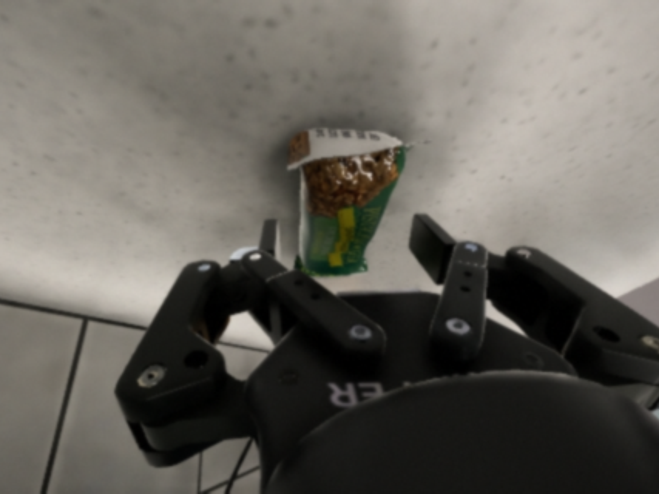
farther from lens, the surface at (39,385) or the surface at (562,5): The surface at (39,385)
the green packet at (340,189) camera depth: 12 cm
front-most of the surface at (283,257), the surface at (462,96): The surface at (462,96)
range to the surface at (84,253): 19 cm
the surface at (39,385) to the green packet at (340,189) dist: 33 cm
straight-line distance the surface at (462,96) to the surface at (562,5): 3 cm
